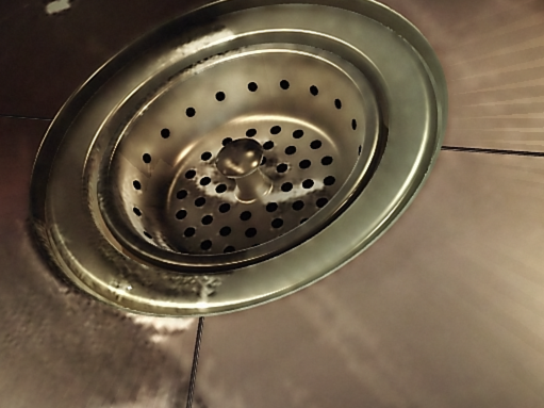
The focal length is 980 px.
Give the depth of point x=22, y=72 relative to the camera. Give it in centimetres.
The depth is 30.3 centimetres.
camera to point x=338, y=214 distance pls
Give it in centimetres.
That's 24.0 centimetres.
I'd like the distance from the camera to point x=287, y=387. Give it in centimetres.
Around 20.5 centimetres.
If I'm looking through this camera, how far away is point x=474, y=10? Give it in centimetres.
It's 26.2 centimetres away.
